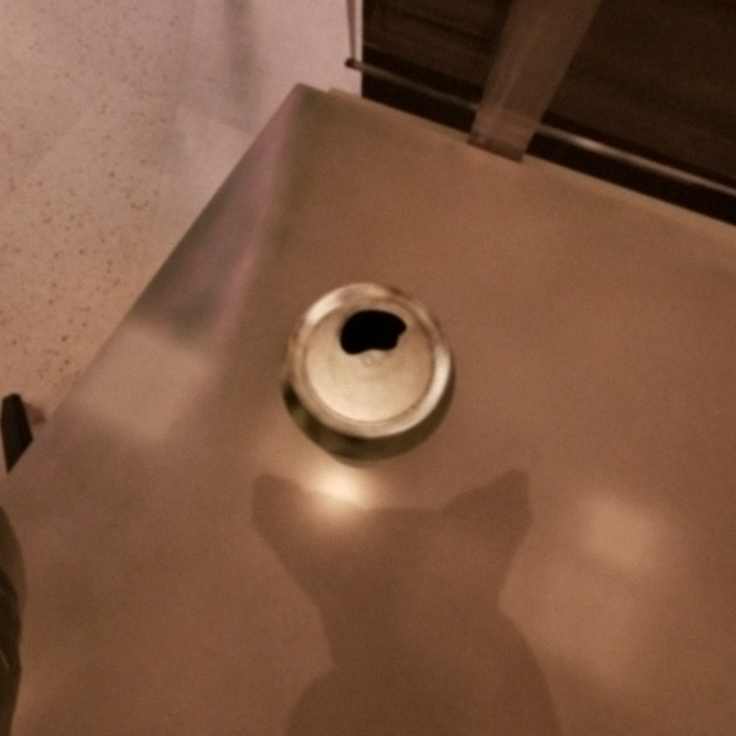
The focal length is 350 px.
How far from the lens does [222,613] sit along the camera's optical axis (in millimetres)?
193

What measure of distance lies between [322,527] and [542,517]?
13.4 centimetres

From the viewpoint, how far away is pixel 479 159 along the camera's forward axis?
298 millimetres

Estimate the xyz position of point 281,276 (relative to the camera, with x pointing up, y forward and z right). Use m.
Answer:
(0.067, 0.259, -0.064)

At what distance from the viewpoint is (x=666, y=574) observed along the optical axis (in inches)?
8.17

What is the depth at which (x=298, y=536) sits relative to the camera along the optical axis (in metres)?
0.206

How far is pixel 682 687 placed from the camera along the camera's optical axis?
0.625ft

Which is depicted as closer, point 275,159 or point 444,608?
point 444,608

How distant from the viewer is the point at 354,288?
0.400ft

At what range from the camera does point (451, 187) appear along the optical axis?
28.8cm

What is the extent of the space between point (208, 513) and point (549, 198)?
1.108 feet

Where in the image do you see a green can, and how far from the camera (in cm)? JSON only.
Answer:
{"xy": [372, 371], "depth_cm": 11.7}

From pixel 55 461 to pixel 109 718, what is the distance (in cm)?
14.6

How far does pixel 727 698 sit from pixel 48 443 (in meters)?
0.421

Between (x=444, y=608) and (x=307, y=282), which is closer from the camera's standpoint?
(x=444, y=608)

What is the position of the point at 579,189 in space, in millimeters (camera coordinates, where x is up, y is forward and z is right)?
(142, 291, 168)

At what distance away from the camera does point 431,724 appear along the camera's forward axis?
0.594ft

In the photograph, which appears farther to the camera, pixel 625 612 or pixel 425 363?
pixel 625 612
